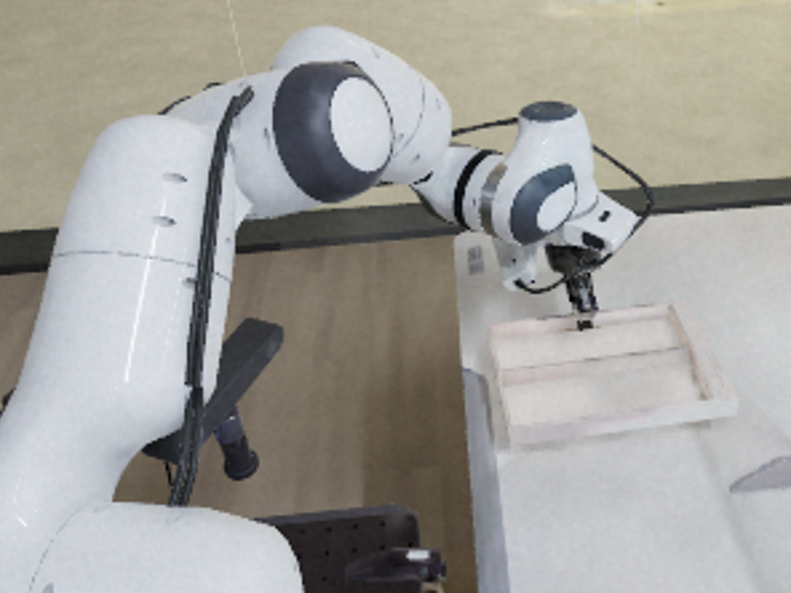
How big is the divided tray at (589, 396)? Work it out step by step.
Real size ≈ 29.4 cm
Edge pixels: (497, 385), (718, 355)
Size in pixels = √((718 − 497)² + (385 − 355)²) = 223 px
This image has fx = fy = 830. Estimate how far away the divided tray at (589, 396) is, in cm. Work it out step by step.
Distance = focal length × real size ÷ size in pixels = 830 × 29.4 ÷ 223 = 109.4 cm
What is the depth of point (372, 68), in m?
0.700
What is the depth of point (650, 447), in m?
1.054
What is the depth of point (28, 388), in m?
0.479
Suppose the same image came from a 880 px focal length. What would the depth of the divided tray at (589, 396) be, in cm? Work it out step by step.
Distance = focal length × real size ÷ size in pixels = 880 × 29.4 ÷ 223 = 116.0 cm
